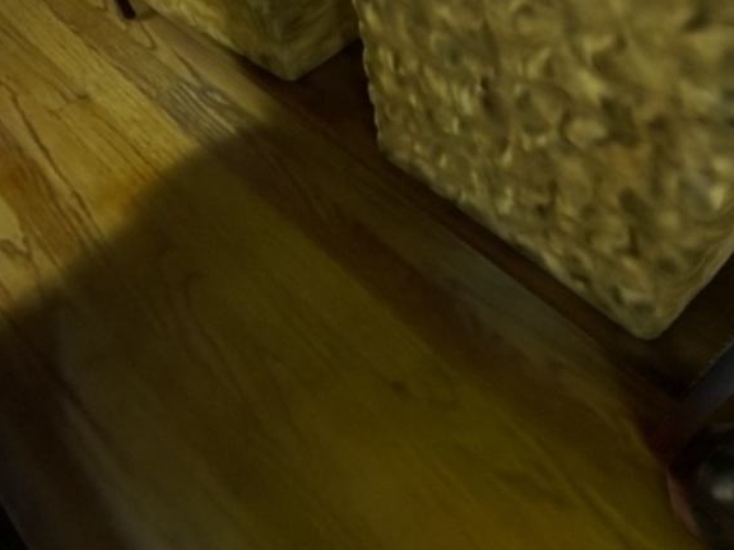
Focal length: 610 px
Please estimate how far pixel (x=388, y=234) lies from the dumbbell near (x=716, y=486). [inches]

14.2 in.

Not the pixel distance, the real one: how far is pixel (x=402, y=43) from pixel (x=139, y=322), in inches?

14.7 in.

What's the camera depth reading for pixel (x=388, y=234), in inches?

24.9 in.

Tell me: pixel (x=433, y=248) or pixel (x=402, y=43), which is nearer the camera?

Pixel (x=402, y=43).

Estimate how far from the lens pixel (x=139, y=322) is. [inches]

24.1 in.

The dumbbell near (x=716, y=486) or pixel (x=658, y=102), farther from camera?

The dumbbell near (x=716, y=486).

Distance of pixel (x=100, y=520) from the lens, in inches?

20.3 in.

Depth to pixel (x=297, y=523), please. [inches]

19.5 in.

